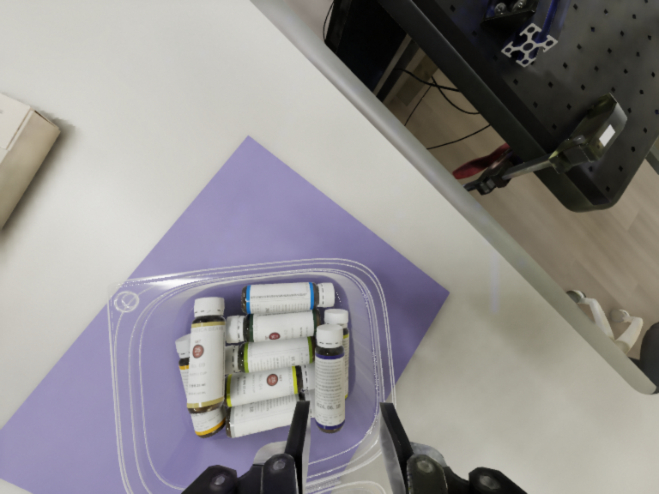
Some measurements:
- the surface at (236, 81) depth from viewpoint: 238 millimeters
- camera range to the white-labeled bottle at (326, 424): 192 millimeters
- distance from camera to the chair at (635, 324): 1124 millimeters
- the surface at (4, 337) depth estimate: 194 millimeters
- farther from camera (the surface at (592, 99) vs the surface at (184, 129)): the surface at (592, 99)
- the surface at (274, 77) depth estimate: 245 millimeters
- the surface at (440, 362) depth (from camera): 268 millimeters
